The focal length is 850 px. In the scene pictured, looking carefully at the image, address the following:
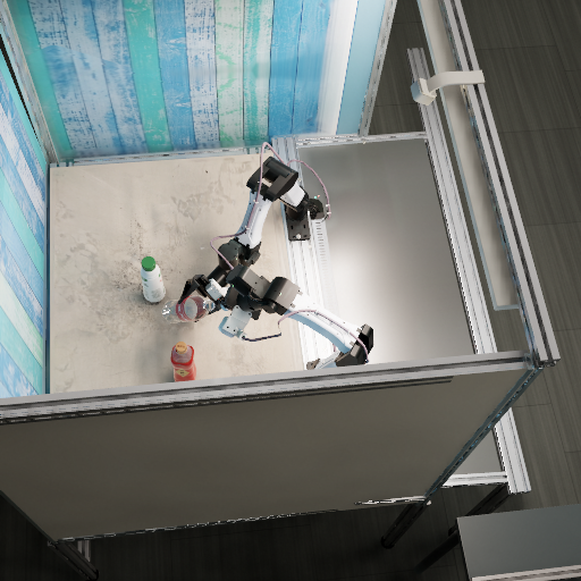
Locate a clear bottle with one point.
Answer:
(177, 312)

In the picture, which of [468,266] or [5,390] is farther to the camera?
[468,266]

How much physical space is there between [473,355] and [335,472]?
2.048 ft

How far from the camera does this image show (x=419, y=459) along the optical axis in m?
1.96

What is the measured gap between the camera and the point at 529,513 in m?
2.36

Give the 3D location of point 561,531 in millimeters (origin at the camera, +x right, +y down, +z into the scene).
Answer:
(748, 666, 2342)

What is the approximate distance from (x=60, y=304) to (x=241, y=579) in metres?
1.17

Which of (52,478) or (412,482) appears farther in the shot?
(412,482)

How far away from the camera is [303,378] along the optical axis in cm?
146.2

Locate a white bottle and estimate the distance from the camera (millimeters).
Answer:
(149,284), 2439 millimeters

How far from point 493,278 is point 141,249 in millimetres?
1363

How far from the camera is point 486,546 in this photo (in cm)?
231.3

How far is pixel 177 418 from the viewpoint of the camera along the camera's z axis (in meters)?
1.50

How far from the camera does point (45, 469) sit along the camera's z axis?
1.69 m

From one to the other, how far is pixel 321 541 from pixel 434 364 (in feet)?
5.70

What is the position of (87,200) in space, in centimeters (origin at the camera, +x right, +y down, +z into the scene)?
(-64.4, -28.7, 269.7)

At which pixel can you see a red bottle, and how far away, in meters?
(180, 372), 2.351 meters

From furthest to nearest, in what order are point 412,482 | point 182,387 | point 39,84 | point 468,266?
1. point 468,266
2. point 39,84
3. point 412,482
4. point 182,387

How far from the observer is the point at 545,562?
2.30 m

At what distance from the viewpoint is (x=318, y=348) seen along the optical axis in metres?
2.51
